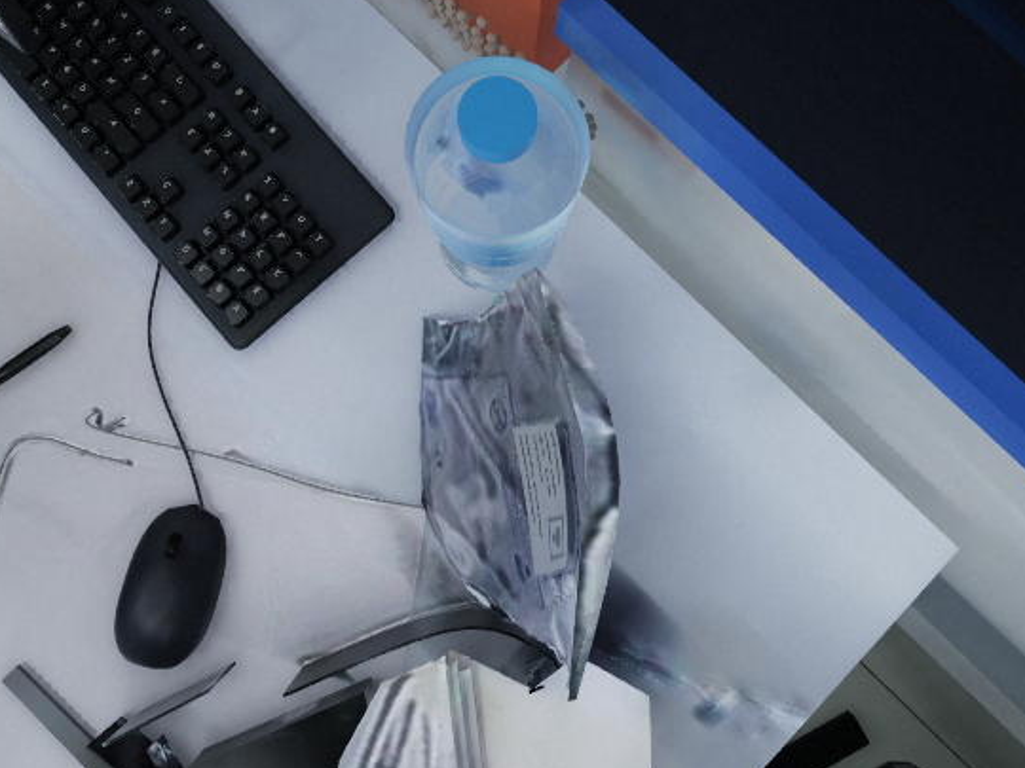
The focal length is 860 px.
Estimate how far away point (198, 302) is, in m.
0.594
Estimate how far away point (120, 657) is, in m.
0.575
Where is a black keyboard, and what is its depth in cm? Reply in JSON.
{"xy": [234, 228], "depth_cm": 59.5}
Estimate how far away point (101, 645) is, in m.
0.576
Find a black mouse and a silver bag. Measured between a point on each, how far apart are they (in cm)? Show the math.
Black mouse: at (169, 632), depth ≈ 54.9 cm
Silver bag: at (547, 416), depth ≈ 48.5 cm
Offset across the image ≈ 28.0 cm
Depth offset = 54.9 − 48.5 = 6.4 cm
Straight-line distance = √(offset across the image² + depth offset²) = √(28.0² + 6.4²) = 28.7 cm
